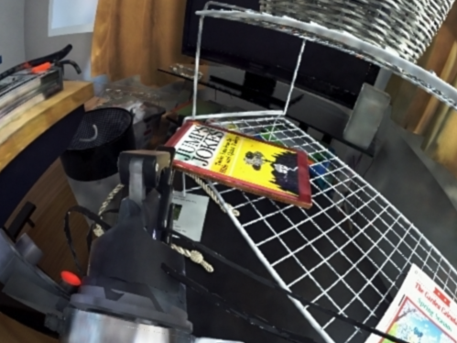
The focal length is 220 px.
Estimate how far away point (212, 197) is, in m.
0.506
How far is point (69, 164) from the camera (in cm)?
51.4
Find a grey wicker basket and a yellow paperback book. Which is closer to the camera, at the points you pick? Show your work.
Grey wicker basket: at (425, 10), depth ≈ 10.1 cm
Yellow paperback book: at (233, 158), depth ≈ 25.2 cm
Depths: 10.1 < 25.2
Closer: grey wicker basket
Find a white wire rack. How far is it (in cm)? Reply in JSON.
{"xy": [279, 281], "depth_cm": 18.6}
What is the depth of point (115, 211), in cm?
16.5
